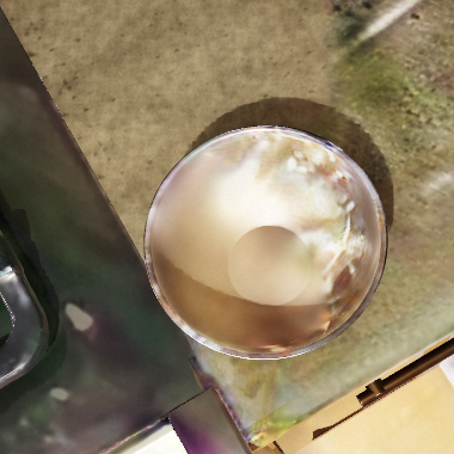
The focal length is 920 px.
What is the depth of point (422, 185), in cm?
53.0
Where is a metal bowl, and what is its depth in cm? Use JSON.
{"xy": [286, 225], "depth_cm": 53.2}
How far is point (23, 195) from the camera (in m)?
0.557
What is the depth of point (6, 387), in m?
0.529
